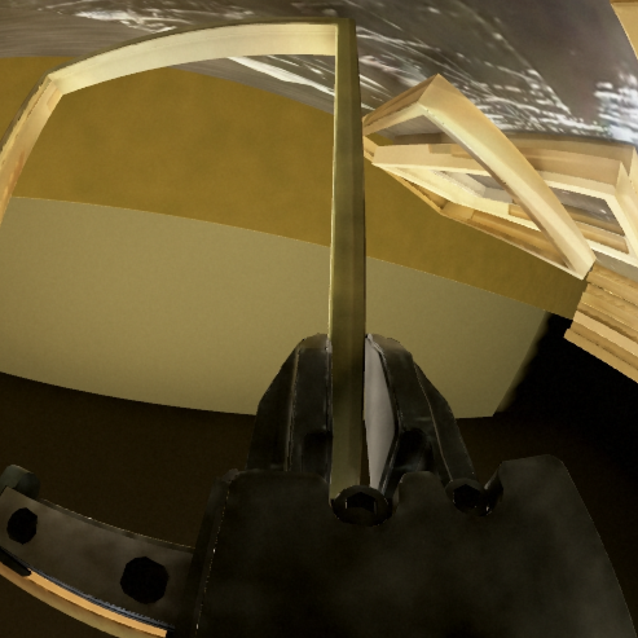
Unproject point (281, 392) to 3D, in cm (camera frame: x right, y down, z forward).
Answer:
(-0.8, 1.6, 7.1)

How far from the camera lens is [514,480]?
2.6cm

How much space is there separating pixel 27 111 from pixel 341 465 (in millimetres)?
264

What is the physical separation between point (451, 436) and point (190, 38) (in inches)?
8.74

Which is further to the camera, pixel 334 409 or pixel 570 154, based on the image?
pixel 570 154

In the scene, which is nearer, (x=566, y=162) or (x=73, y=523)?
(x=73, y=523)

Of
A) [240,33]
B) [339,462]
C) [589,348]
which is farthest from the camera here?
[589,348]

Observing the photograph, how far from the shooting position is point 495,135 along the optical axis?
165 millimetres

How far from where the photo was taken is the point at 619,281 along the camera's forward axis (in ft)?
1.806

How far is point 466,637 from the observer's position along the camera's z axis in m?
0.013

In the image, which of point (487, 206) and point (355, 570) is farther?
point (487, 206)

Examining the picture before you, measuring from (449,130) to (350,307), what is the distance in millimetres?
149

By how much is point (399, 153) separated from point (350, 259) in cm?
31.3

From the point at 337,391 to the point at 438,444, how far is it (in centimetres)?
4.3

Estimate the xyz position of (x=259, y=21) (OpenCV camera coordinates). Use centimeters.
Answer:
(-3.3, -16.5, 12.6)

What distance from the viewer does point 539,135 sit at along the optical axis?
20.0cm

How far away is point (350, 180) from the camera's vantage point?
0.103 meters

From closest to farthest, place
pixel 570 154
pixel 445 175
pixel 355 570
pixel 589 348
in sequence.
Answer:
pixel 355 570, pixel 570 154, pixel 445 175, pixel 589 348

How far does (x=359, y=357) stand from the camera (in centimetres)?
9.2

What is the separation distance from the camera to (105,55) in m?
0.125

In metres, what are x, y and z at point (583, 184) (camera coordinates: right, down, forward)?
(0.173, -0.088, 0.152)

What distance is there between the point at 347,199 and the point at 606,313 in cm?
83.4

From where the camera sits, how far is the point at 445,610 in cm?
1.6
